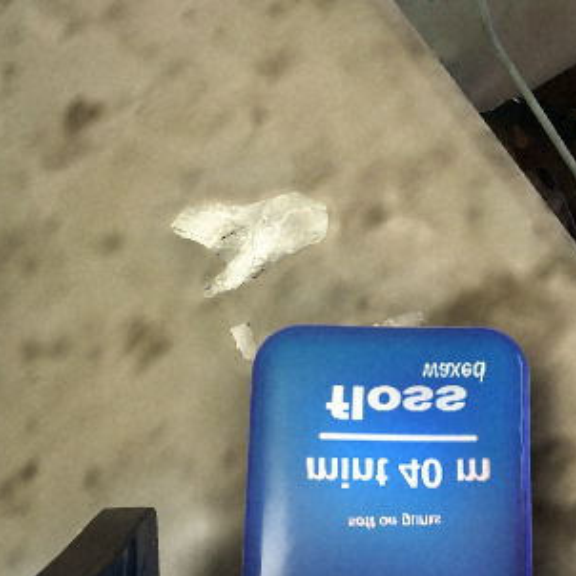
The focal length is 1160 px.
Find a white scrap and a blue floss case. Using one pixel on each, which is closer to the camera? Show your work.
White scrap: at (277, 239), depth ≈ 18.5 cm
Blue floss case: at (414, 487), depth ≈ 15.8 cm
Comparison: 15.8 < 18.5
Closer to the camera: blue floss case
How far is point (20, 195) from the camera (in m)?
0.190
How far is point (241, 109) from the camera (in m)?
0.194
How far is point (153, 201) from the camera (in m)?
0.189
